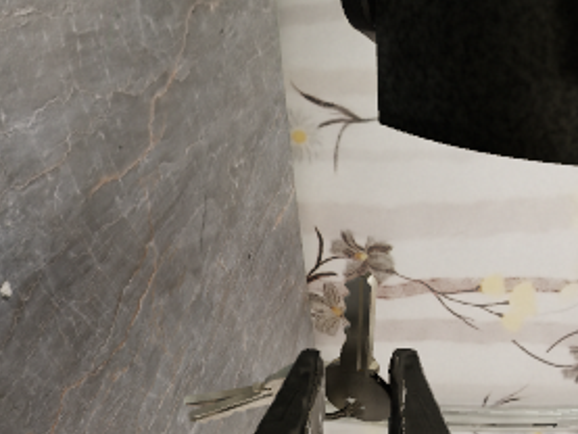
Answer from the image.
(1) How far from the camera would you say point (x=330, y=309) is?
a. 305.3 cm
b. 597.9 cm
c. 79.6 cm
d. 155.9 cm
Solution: c
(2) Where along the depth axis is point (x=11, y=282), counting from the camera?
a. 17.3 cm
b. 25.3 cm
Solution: b
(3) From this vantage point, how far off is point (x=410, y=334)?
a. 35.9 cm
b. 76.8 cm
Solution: b
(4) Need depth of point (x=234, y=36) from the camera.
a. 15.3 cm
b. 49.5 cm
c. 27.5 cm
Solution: b
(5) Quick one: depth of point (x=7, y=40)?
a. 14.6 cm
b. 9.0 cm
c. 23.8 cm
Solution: c
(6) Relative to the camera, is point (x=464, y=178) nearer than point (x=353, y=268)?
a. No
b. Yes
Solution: b
